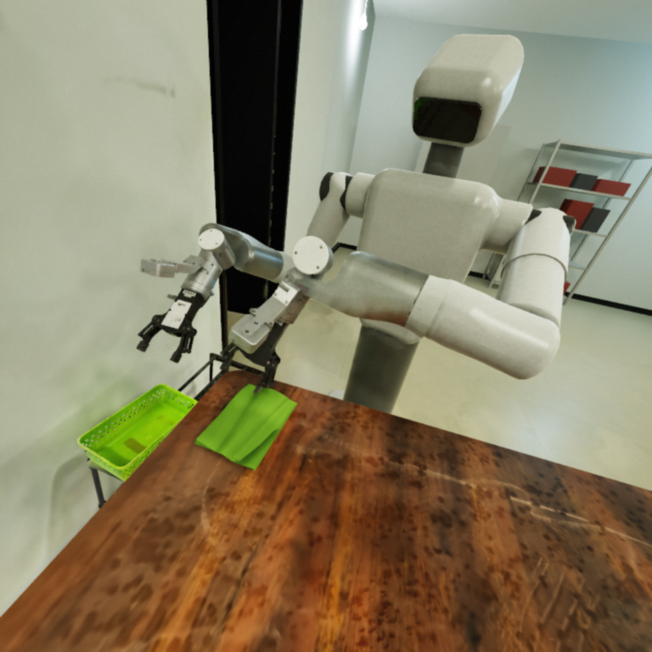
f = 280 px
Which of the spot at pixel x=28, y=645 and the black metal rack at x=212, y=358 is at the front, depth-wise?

the spot at pixel x=28, y=645

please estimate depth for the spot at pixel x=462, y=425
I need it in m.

about 1.628 m

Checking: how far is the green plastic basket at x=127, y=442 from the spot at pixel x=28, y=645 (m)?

about 0.602 m

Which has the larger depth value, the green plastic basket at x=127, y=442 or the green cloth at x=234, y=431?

the green plastic basket

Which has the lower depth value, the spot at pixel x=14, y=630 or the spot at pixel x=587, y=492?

the spot at pixel x=14, y=630

